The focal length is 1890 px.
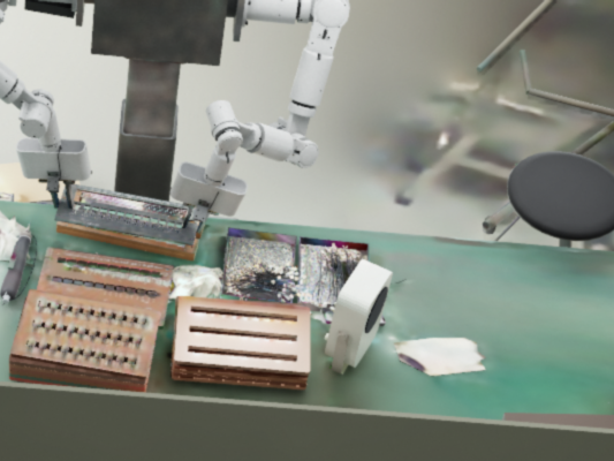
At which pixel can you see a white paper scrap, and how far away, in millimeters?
(433, 350), 4385 millimeters

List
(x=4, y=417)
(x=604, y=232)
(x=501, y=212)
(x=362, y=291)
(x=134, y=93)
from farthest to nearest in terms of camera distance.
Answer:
(x=501, y=212)
(x=604, y=232)
(x=134, y=93)
(x=362, y=291)
(x=4, y=417)

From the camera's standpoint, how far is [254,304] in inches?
170.00

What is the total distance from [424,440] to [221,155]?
0.83 meters

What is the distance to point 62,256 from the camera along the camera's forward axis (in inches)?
174.68

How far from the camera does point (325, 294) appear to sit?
4462 mm

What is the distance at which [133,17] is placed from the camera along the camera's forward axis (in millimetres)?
4339

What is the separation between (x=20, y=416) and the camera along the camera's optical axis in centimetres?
378.2

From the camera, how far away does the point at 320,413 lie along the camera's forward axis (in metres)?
3.78

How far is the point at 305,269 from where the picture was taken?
177.83 inches

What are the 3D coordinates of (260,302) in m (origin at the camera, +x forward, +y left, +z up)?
(4.341, 0.106, -0.165)

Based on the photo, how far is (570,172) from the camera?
5.36 m

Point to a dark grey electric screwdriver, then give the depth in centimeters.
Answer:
(24, 242), 441.5 centimeters

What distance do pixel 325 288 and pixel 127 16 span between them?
78.9 cm

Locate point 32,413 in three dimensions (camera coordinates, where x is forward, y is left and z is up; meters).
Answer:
(3.775, 0.548, -0.365)

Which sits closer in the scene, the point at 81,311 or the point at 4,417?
the point at 4,417

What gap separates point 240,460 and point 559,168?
1822 mm

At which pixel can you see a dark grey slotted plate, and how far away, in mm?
(188, 239), 4430 mm

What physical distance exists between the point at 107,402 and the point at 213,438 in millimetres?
236

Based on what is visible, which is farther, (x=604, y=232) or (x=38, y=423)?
(x=604, y=232)
